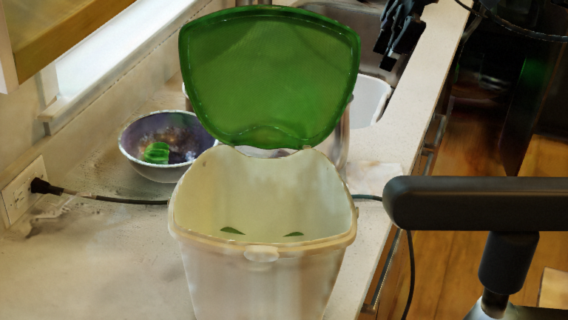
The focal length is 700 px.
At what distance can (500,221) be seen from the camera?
44.7 cm

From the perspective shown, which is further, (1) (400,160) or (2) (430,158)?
(2) (430,158)

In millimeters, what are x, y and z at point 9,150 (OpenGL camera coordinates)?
(-479, 17, -1217)

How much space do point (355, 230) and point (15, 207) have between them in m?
0.630

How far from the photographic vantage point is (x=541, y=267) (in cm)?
254.1

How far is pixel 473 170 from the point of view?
9.882 feet

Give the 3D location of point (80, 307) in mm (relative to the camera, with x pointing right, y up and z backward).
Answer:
(-323, -233, -1105)

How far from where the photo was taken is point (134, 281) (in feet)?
3.787

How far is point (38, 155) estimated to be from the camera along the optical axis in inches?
50.03

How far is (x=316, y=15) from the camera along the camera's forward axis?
102.5 cm

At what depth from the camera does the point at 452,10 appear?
212.1 cm

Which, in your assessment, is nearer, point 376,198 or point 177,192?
point 177,192

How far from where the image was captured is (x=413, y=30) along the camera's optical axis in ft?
3.392

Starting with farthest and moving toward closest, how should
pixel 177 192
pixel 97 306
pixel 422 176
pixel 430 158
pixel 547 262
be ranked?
pixel 547 262 > pixel 430 158 > pixel 97 306 > pixel 177 192 > pixel 422 176

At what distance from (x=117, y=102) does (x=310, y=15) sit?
2.018ft

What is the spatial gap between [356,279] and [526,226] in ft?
2.459

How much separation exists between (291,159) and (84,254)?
411 millimetres
